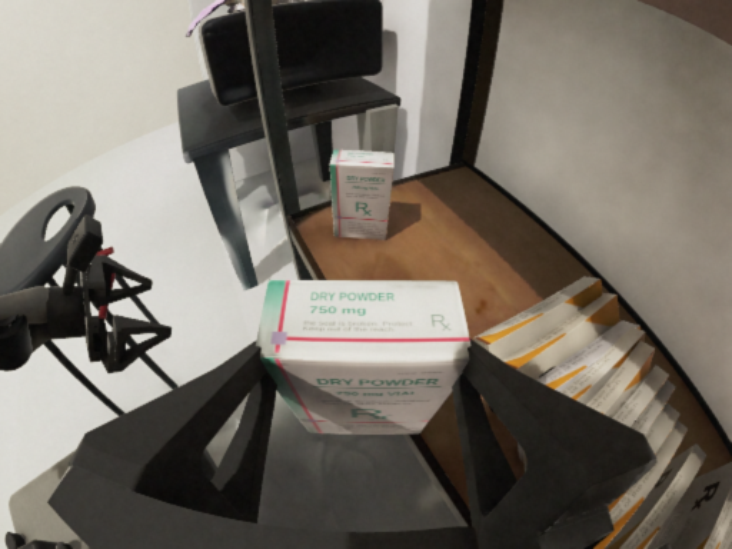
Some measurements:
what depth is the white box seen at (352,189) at 349 millimetres
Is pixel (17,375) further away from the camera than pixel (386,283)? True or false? true
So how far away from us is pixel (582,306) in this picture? 255 millimetres
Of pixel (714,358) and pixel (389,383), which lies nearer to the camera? pixel (389,383)
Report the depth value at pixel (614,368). 198 millimetres
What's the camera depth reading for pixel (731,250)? 181 millimetres
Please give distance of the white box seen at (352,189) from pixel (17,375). 1200 millimetres
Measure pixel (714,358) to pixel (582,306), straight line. 233 millimetres
